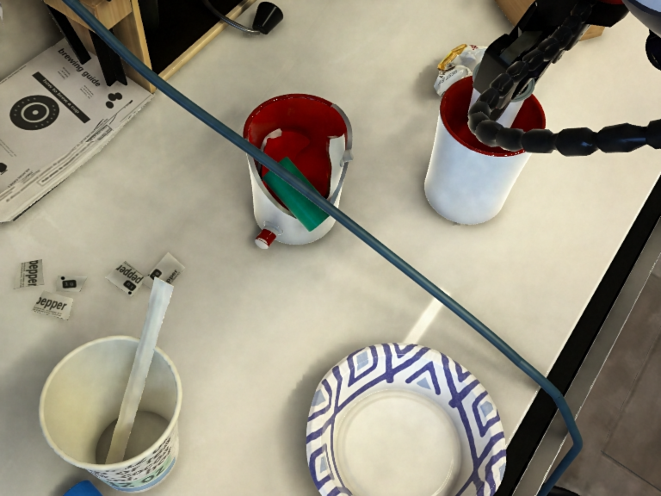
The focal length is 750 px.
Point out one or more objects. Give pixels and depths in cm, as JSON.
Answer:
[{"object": "white stick", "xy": [163, 293], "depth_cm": 47.3}, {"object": "dark blue cable", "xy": [282, 172], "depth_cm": 57.7}]

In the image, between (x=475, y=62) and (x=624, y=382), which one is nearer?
(x=475, y=62)

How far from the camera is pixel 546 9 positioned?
1.571ft

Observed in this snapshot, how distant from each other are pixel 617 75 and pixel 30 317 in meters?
0.645

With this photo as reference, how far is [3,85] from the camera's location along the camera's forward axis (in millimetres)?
739

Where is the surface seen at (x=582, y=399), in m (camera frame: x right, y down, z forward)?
(0.226, 0.135, 0.672)

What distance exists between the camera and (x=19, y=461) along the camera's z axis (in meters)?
0.558

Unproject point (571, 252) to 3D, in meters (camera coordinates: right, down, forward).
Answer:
(0.222, 0.004, 0.691)

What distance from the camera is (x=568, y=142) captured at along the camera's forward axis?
0.290 metres

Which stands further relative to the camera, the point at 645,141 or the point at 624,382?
the point at 624,382

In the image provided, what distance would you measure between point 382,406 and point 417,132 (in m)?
0.294

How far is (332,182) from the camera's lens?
24.14 inches

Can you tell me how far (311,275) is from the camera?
0.660 m

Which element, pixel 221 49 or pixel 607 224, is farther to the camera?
pixel 221 49

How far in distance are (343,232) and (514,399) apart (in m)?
0.208

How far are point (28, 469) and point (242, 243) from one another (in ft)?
0.823

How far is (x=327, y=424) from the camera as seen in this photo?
22.14 inches

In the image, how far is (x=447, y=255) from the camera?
26.79 inches
